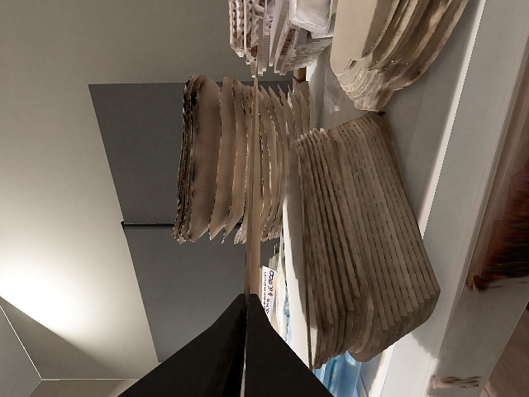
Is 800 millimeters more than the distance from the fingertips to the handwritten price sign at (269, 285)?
yes
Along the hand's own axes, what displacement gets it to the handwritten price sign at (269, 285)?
right: 18 millimeters, down: 228 millimeters, forward: 328 millimeters
